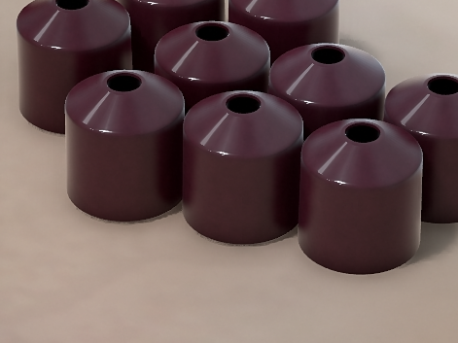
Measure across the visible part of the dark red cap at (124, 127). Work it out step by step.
True size ≈ 3.8 cm
Endpoints: (124, 70), (124, 222)
Size in the image = 222 - 70 = 152 px
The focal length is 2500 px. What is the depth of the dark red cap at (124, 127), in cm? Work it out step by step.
Depth = focal length * true size / size in the image = 2500 * 3.8 / 152 = 62.5 cm
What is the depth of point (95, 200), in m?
0.619
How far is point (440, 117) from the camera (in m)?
0.615
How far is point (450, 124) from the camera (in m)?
0.614
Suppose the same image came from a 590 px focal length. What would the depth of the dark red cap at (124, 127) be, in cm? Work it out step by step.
Depth = focal length * true size / size in the image = 590 * 3.8 / 152 = 14.8 cm
